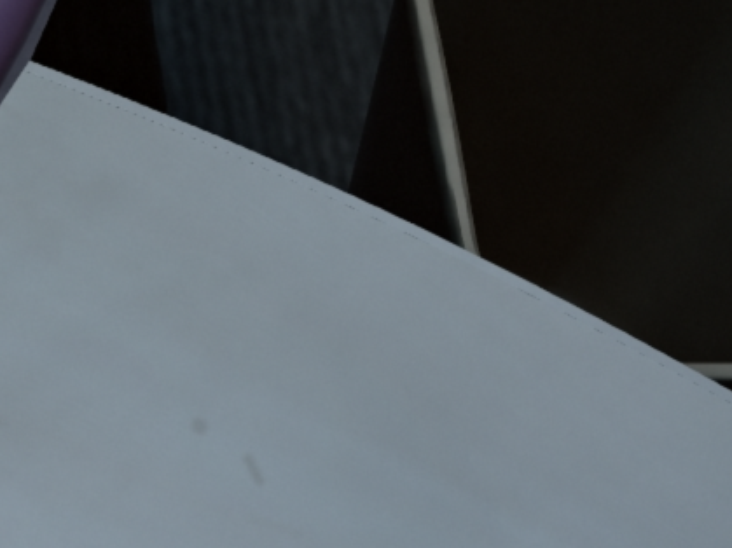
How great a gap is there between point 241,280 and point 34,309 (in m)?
0.06

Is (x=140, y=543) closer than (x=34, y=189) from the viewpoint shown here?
Yes

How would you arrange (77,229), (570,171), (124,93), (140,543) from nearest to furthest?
(140,543) < (77,229) < (570,171) < (124,93)

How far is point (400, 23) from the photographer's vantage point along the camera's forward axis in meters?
0.71

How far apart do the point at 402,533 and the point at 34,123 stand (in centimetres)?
14.1

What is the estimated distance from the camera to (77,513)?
0.51 meters

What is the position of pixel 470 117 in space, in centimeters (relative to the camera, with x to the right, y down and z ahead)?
(4.0, -5.9, 83.2)

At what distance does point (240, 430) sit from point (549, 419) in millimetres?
83

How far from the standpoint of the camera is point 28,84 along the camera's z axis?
567 mm

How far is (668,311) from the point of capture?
2.951ft

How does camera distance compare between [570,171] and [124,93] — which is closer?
[570,171]

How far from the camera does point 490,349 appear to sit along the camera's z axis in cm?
57.0

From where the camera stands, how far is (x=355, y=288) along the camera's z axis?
1.858 ft

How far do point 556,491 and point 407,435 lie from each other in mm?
41

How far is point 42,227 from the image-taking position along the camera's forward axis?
54.7cm

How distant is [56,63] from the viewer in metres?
0.93

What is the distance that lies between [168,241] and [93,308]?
0.094 ft

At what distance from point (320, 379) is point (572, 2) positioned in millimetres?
280

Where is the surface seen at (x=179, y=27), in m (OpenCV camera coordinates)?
(-0.082, -0.108, 0.958)

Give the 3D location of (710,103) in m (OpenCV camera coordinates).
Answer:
(0.132, -0.065, 0.838)

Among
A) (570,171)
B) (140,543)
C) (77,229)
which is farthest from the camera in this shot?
(570,171)

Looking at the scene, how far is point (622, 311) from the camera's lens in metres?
0.92

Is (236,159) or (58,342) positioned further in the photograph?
(236,159)
